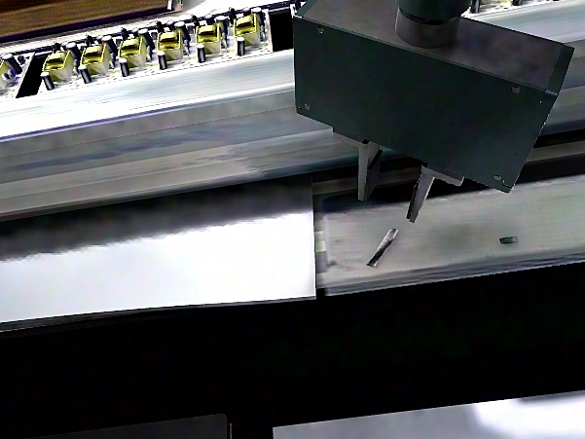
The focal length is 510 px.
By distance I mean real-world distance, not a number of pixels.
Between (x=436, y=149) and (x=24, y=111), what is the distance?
34.3cm

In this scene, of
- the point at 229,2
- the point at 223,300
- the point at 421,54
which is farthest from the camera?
the point at 229,2

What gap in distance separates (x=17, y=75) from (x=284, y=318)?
2.651ft

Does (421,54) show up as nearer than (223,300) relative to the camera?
Yes

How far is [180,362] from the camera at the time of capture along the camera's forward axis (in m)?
1.129

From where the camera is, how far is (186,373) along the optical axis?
1.115 meters

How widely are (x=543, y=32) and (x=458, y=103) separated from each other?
17.0 centimetres

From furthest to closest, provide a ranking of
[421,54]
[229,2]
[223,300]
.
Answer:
[229,2] > [223,300] > [421,54]

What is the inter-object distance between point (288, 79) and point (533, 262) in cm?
25.4

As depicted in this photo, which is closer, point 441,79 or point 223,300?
point 441,79

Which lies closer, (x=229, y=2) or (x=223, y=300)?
(x=223, y=300)

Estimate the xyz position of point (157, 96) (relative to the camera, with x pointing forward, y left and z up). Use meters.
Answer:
(0.413, 0.113, 0.104)

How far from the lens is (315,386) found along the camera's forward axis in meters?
1.065

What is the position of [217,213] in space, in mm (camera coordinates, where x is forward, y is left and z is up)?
(507, 75, 9)

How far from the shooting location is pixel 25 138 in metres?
0.412

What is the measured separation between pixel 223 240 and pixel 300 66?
0.213 meters

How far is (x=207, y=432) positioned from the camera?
2.582 feet

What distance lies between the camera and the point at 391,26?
28.6 centimetres

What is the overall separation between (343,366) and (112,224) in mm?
690

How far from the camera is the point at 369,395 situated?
1.043m

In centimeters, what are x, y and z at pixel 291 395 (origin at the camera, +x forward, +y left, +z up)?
(106.2, 0.5, -33.4)

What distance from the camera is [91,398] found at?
3.650ft

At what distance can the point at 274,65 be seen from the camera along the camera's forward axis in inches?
16.35
